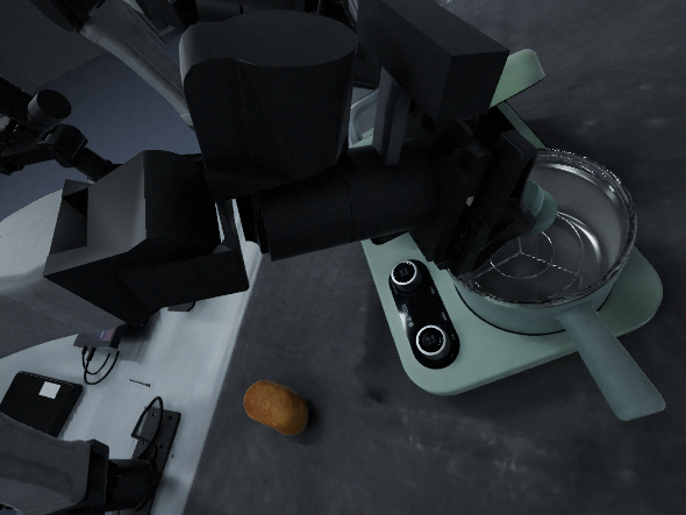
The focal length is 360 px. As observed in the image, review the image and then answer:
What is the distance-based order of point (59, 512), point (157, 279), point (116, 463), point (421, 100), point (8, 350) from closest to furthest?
point (421, 100) → point (157, 279) → point (8, 350) → point (59, 512) → point (116, 463)

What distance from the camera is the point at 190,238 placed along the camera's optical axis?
0.538ft

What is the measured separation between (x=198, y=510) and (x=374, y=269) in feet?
1.308

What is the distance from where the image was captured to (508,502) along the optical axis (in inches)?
13.49

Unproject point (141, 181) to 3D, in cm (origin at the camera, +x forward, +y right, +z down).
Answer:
(17.9, -10.0, -3.8)

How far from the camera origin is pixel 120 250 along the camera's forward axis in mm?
159

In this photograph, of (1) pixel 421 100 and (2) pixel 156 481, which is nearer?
(1) pixel 421 100

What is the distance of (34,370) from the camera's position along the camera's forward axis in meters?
0.762

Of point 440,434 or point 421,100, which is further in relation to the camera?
point 440,434

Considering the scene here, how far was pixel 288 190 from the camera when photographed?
0.184 m

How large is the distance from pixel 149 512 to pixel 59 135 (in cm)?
81.6

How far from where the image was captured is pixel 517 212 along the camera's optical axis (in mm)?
246

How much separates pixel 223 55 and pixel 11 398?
0.915 m

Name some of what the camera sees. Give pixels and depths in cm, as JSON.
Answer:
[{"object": "brown potato", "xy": [261, 398], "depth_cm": 45.6}, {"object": "mint green pot", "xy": [602, 355], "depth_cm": 26.0}]

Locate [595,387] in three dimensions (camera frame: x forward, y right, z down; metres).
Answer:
(0.350, 0.252, 0.129)

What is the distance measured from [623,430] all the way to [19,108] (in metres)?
1.109

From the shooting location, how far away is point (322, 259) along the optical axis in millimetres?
578

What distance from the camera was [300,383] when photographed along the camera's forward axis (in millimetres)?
499
